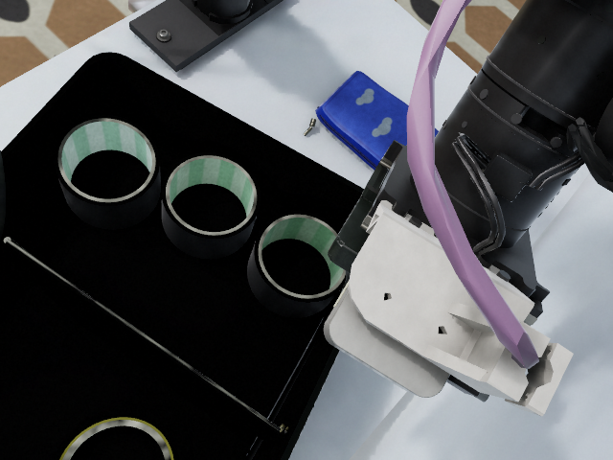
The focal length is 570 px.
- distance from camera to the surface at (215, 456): 0.469 m.
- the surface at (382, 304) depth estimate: 0.180 m.
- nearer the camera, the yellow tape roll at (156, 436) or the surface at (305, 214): The yellow tape roll at (156, 436).
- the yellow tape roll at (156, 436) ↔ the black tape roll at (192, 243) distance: 0.161 m.
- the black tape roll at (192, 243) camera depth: 0.507 m.
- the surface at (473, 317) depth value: 0.173 m.
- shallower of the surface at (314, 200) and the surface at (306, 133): The surface at (314, 200).
